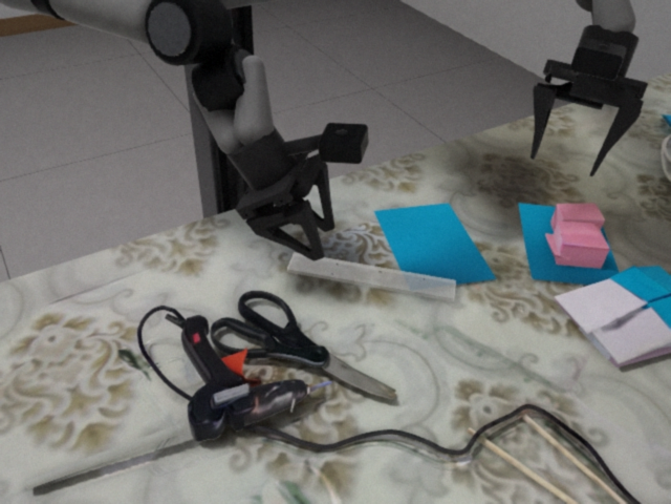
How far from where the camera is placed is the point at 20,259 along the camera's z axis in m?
1.768

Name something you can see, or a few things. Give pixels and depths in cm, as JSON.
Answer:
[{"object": "pink stepped block", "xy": [584, 221], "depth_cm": 73.5}, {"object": "clear ruler", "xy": [406, 281], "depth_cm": 67.7}, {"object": "black scissors", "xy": [294, 342], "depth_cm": 59.6}, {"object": "blue paper sheet", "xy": [442, 240], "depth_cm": 74.1}, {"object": "black power cord", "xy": [491, 423], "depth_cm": 53.7}]

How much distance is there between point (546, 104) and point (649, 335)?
0.262 m

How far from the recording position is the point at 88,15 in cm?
58.2

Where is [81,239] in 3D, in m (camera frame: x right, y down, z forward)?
(-0.781, -0.037, 1.846)

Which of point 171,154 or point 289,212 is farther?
point 171,154

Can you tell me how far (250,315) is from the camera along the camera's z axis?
2.029ft

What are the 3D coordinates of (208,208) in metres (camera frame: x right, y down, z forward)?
(-0.276, -0.094, 1.302)

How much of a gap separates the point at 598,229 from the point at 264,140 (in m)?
0.418

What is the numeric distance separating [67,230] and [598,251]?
1.642 metres

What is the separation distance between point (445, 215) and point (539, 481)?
1.198ft

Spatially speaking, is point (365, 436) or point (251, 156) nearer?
point (365, 436)

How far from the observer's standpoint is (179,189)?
206.4 centimetres

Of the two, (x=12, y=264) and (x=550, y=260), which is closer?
(x=550, y=260)

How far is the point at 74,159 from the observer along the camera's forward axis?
7.134 feet

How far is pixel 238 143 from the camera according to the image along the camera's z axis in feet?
1.941

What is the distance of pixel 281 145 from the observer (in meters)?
0.600

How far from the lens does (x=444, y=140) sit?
7.840 feet
